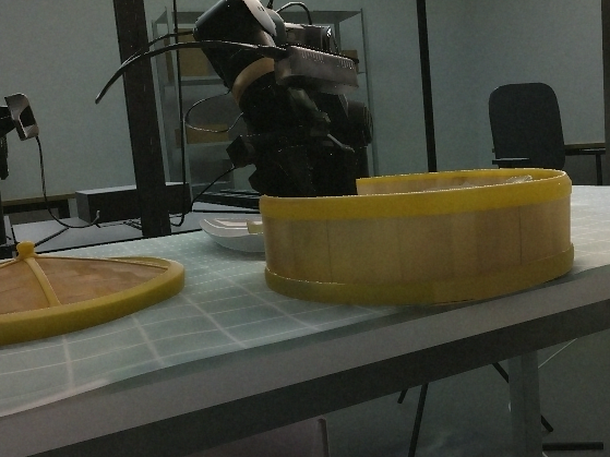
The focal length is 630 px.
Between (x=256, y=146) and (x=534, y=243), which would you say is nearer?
(x=534, y=243)

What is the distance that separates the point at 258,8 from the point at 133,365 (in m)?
0.378

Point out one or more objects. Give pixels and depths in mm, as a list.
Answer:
- bamboo steamer basket (522, 248): 434 mm
- plate (238, 239): 677 mm
- bamboo steamer lid (33, 289): 472 mm

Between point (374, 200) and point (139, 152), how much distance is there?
733mm

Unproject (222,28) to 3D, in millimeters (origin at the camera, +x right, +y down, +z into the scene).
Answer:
(-76, -184, 583)

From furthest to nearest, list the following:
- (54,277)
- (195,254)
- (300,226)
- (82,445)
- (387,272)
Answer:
(195,254), (54,277), (300,226), (387,272), (82,445)

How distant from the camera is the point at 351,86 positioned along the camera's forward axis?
20.41 inches

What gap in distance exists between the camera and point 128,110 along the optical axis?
107.8 centimetres

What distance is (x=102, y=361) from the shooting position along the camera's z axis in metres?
0.370

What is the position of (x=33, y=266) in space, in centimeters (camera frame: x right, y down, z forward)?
(-21.8, 3.1, 51.0)

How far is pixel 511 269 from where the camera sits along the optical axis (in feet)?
1.410

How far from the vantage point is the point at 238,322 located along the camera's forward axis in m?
0.422

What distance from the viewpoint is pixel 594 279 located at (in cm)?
48.4

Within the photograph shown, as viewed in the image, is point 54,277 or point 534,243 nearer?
point 534,243

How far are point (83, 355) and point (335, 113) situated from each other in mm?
723

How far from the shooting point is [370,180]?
66.4 centimetres

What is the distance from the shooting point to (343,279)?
0.444m

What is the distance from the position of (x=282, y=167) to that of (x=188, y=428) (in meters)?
0.214
